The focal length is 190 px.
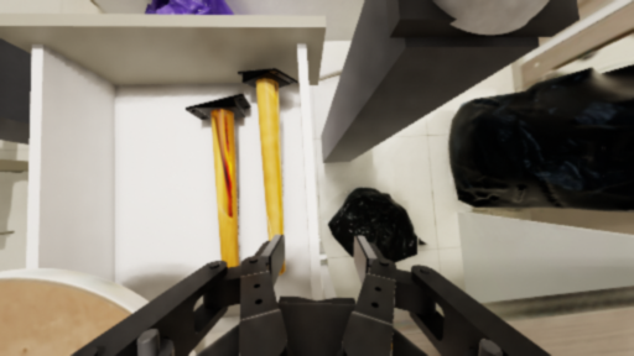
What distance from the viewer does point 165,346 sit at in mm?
62

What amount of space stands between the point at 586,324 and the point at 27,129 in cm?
76.4

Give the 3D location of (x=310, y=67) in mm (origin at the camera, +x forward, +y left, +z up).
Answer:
(299, 11, 176)

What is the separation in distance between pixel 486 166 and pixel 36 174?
1.164m

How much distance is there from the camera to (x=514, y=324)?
6.59 inches

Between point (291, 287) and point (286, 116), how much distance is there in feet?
0.952

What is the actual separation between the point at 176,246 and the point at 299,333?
13.18 inches

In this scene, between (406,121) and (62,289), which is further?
(406,121)

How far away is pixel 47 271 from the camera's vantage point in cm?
14.0

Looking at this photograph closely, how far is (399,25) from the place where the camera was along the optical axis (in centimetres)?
16.5

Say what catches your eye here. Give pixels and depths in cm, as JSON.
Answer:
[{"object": "large black rubbish bag", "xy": [500, 148], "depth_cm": 72.3}]

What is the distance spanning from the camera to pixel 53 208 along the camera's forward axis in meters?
0.228

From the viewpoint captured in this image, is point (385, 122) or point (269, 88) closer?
point (269, 88)

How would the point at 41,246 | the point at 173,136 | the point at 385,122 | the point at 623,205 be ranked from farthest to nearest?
the point at 623,205 > the point at 385,122 > the point at 173,136 > the point at 41,246

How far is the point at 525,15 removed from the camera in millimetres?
159

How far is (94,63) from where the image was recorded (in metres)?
0.264

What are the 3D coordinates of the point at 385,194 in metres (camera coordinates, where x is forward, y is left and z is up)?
(0.905, -0.330, -0.080)

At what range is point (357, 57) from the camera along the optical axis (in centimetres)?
32.2
